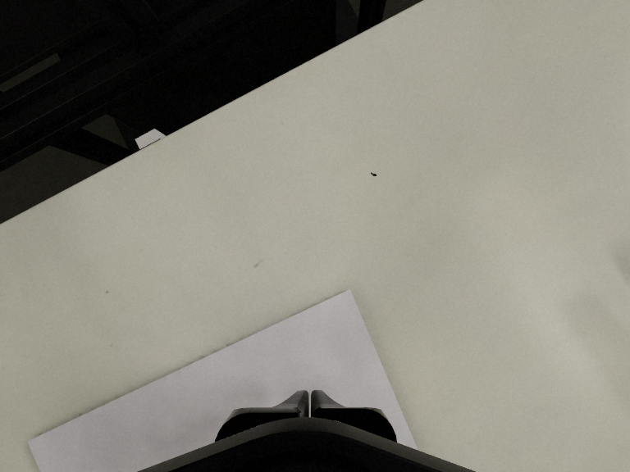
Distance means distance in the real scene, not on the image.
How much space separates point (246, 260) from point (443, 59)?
0.163 meters

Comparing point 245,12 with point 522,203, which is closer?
point 522,203

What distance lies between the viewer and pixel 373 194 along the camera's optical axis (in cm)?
18.0

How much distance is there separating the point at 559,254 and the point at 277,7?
252mm

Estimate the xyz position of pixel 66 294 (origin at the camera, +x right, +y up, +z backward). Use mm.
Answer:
(-150, -36, -190)

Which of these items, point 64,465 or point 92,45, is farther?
point 92,45

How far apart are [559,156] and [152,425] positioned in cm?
27.8

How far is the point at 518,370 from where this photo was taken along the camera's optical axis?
17.3cm

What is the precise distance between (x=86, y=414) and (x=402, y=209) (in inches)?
8.68

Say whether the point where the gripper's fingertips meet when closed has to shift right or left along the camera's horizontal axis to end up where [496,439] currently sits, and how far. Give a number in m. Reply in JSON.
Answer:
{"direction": "right", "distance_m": 0.103}

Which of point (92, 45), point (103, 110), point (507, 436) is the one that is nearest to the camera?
point (507, 436)

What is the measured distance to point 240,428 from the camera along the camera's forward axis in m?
0.088

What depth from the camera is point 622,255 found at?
6.75 inches

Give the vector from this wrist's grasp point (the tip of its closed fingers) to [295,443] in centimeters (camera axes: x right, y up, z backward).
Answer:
(-0.2, 4.3, 8.6)

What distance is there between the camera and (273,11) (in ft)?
0.775

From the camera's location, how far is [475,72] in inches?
7.02

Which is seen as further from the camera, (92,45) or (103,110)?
(103,110)

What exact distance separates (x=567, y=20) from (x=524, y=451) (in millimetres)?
241

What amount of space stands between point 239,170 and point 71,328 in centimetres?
13.9

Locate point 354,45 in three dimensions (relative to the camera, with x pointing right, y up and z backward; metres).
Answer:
(0.023, 0.111, -0.183)

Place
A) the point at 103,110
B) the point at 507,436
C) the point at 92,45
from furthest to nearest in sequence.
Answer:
the point at 103,110, the point at 92,45, the point at 507,436

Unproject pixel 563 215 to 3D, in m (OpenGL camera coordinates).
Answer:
(0.138, 0.011, -0.174)

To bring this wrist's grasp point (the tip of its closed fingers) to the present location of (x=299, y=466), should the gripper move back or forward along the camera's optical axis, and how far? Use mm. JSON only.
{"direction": "back", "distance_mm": 91}

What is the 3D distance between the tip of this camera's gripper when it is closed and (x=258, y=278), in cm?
7.6

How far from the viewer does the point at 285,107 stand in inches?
7.26

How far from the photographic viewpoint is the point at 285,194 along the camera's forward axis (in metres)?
0.183

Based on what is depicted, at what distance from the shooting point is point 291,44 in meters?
0.529
